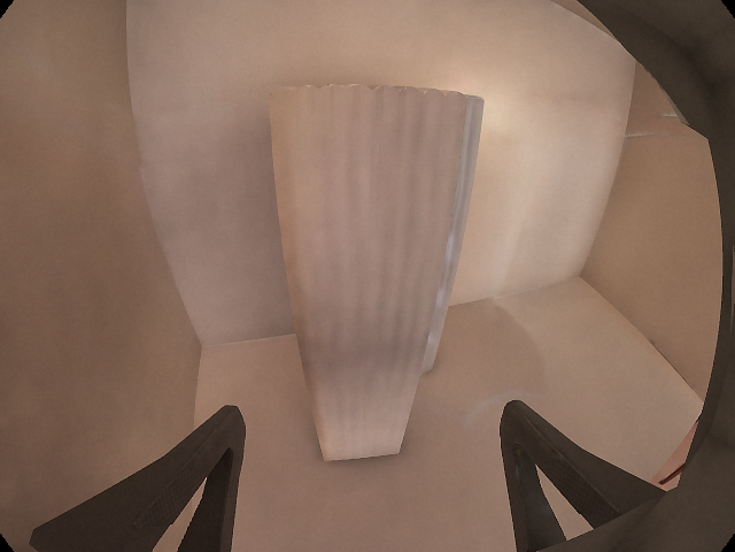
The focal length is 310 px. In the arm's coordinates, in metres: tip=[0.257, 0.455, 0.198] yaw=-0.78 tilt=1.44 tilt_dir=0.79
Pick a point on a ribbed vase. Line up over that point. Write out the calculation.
Ribbed vase: pixel (374, 216)
Spot straight below the gripper: (366, 501)
Error right in the picture ~ -0.001 m
Error up in the picture ~ 0.034 m
Picture right, in the arm's axes = (cos(yaw), sin(yaw)) = (cos(-0.78), sin(-0.78)) = (0.711, -0.703)
Picture up, in the arm's axes = (-sin(yaw), cos(yaw)) = (0.703, 0.711)
Move = error right * picture right + error up * picture up = -0.001 * (0.711, -0.703) + 0.034 * (0.703, 0.711) = (0.023, 0.025) m
Goal = tip + move = (0.257, 0.455) + (0.023, 0.025) = (0.280, 0.480) m
Length of the move = sqrt(0.023**2 + 0.025**2) = 0.034 m
Already lined up (within 0.02 m)? 0.034 >= 0.02, so no
